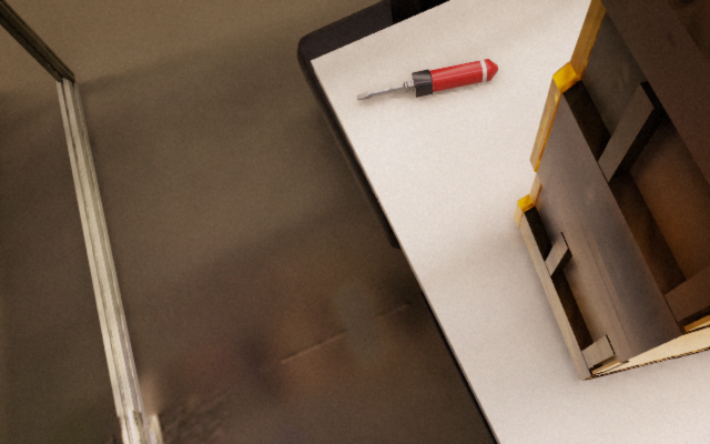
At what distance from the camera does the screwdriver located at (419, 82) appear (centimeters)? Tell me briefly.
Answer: Somewhere near 52.8 cm.
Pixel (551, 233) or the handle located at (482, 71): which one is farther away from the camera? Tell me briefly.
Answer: Probably the handle located at (482, 71).
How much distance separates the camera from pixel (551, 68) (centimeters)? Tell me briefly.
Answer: It's roughly 53.6 cm from the lens.
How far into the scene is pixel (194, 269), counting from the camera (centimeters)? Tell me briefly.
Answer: 121.4 cm.
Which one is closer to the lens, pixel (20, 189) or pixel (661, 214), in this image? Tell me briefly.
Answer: That's pixel (661, 214).
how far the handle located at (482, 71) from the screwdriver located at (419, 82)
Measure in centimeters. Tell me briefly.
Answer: Straight line: 6.4 cm.
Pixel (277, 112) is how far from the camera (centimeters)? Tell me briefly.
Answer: Roughly 138.1 cm from the viewpoint.
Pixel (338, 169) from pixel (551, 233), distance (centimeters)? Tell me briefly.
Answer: Close to 91.7 cm.
